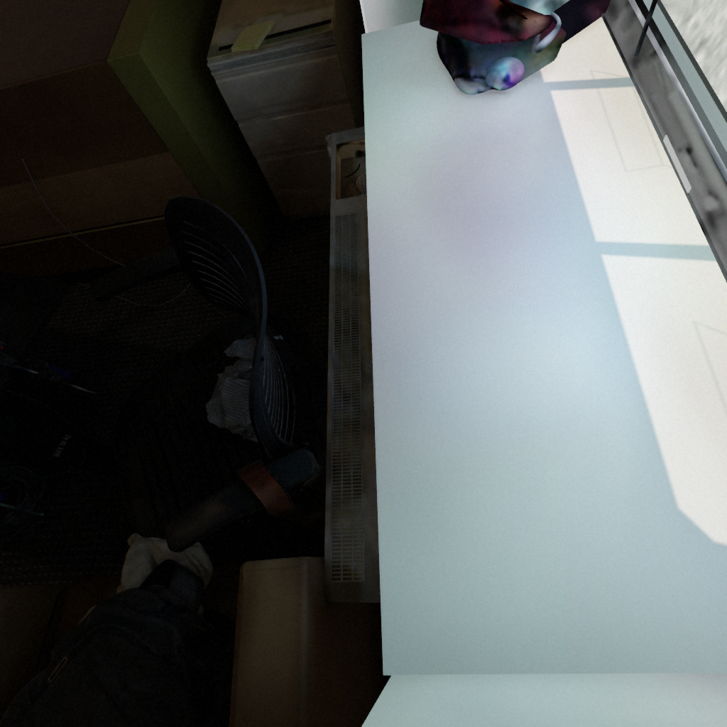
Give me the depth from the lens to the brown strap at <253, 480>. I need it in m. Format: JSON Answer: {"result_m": 0.644}
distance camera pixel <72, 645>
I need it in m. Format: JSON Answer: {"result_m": 0.733}
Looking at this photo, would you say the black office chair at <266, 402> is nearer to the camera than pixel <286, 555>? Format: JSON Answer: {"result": true}
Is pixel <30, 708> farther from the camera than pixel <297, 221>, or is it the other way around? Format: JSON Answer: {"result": "pixel <297, 221>"}
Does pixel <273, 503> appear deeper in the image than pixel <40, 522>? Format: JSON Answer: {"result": false}
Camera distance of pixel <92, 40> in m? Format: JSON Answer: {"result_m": 1.146}
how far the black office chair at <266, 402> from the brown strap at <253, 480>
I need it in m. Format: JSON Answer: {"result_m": 0.120}
